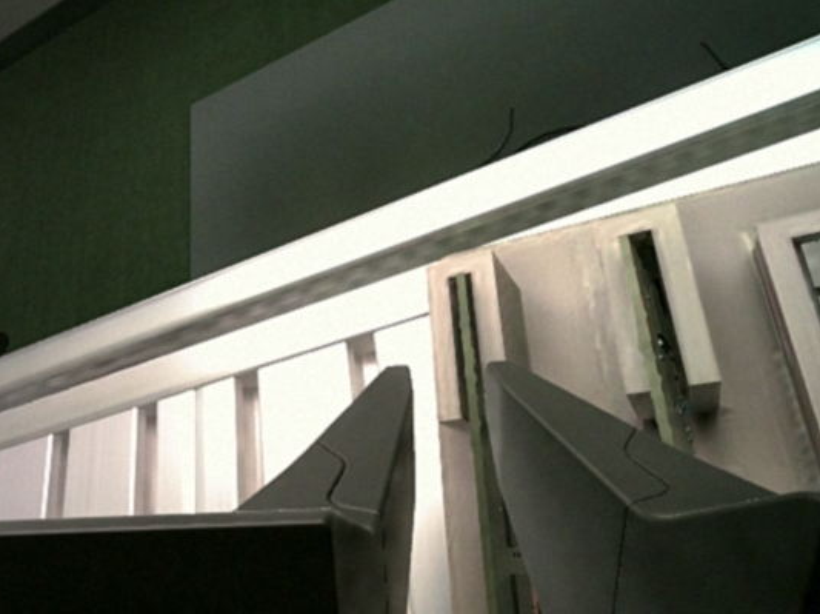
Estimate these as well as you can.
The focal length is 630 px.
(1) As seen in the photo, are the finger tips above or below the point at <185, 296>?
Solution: below
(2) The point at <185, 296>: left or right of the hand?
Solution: left
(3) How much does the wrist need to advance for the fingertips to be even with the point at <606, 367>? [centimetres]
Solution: 2.5 cm
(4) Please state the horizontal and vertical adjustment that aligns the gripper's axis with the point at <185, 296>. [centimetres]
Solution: left: 7.8 cm, down: 2.1 cm
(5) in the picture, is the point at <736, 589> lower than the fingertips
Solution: yes
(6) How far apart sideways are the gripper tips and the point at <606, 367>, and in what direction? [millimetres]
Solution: right: 38 mm
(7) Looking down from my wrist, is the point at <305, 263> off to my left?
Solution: yes
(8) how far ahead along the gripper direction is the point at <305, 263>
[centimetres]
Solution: 9.0 cm
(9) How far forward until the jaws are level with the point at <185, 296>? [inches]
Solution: 4.1 in
